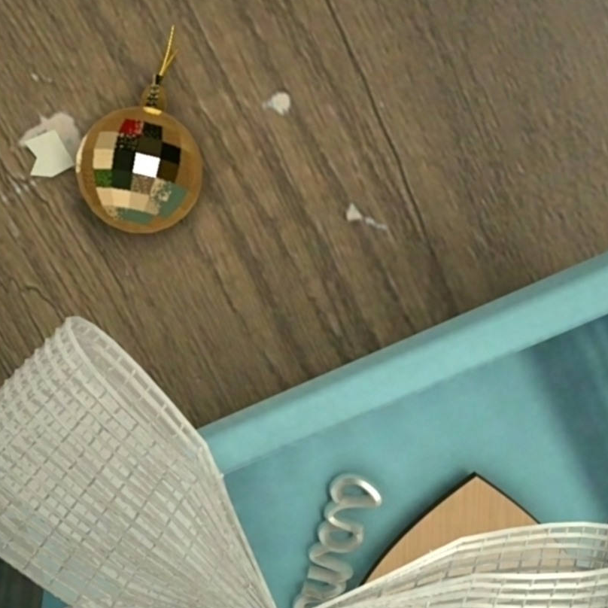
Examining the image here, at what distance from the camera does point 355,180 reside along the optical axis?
0.217 m

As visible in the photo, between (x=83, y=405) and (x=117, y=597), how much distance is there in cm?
2.3

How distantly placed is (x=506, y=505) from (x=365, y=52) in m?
0.123

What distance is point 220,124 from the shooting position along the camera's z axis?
21.7 cm

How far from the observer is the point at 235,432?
0.146 metres

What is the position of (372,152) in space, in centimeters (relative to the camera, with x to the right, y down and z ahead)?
(1.7, -3.9, 21.5)

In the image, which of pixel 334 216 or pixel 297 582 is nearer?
pixel 334 216

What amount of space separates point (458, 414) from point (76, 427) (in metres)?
0.159

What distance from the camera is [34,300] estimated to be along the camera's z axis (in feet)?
0.767

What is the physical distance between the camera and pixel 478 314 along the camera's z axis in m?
0.140

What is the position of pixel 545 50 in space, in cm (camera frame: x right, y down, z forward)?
(5.9, -6.2, 20.5)

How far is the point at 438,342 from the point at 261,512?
0.120 meters

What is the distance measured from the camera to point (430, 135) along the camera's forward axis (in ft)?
0.698

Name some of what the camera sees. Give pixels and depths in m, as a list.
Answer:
- small gold ball ornament (126,162): 0.193 m
- white scrap (50,152): 0.221 m
- white lettering ornament (308,591): 0.239 m

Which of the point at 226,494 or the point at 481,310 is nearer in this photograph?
the point at 226,494

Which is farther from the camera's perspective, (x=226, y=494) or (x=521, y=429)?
(x=521, y=429)

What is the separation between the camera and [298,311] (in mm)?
227

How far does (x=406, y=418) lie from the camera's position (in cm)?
22.9
